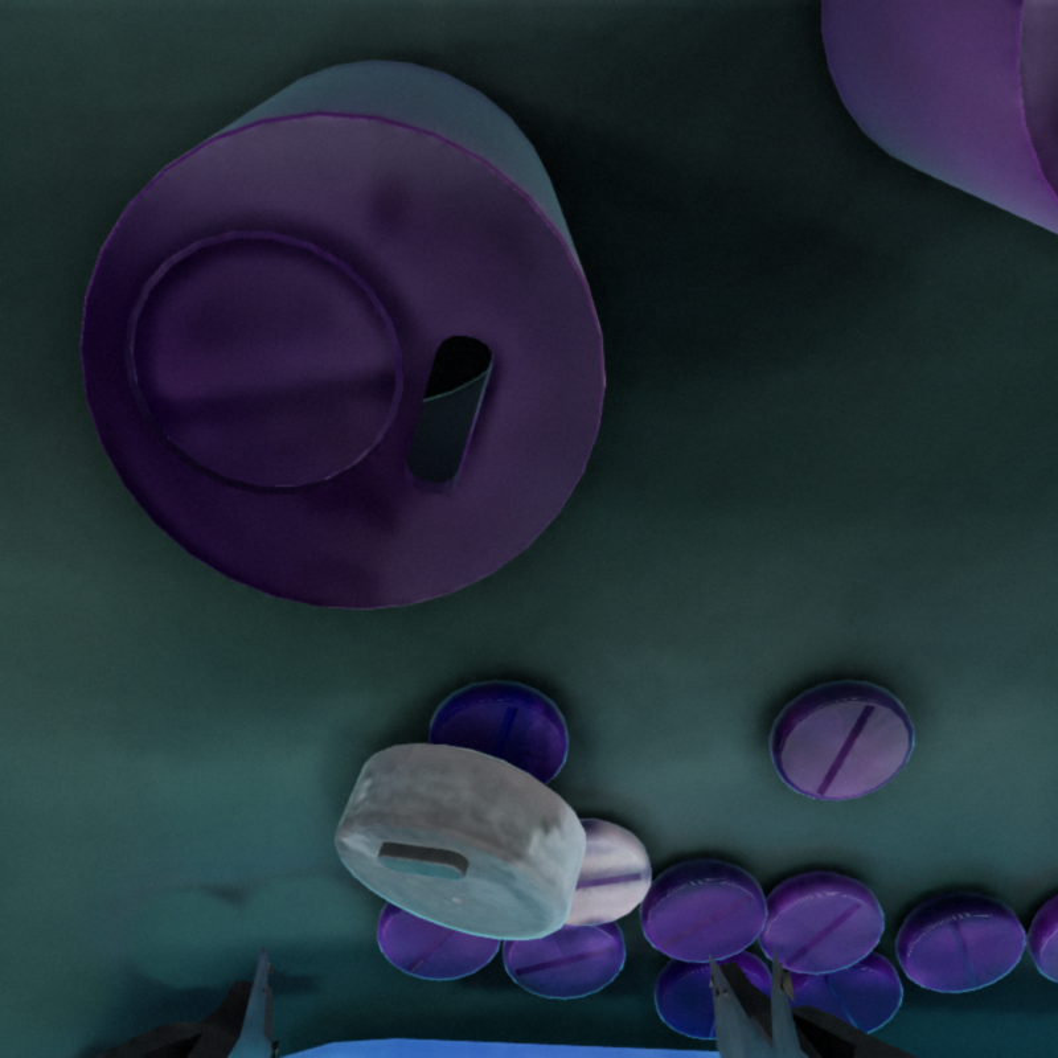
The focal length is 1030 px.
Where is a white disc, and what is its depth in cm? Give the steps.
Pixel: (456, 848)
Edge pixels: (348, 801), (577, 877)
Size in pixels = sqrt((577 - 348)^2 + (877 - 801)^2) = 241 px
Real size ≈ 2.2 cm
Depth = focal length * real size / size in pixels = 1030 * 2.2 / 241 = 9.4 cm
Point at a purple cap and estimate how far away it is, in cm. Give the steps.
Pixel: (259, 234)
Edge pixels: (211, 136), (494, 571)
Size in pixels = sqrt((494 - 211)^2 + (571 - 136)^2) = 519 px
Real size ≈ 2.7 cm
Depth = focal length * real size / size in pixels = 1030 * 2.7 / 519 = 5.4 cm
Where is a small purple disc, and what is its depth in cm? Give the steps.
Pixel: (848, 747)
Edge pixels: (777, 772), (904, 708)
Size in pixels = sqrt((904 - 777)^2 + (772 - 708)^2) = 142 px
Real size ≈ 1.3 cm
Depth = focal length * real size / size in pixels = 1030 * 1.3 / 142 = 9.4 cm
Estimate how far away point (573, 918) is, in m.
0.111
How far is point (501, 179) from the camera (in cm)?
4.9
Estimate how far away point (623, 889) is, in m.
0.109
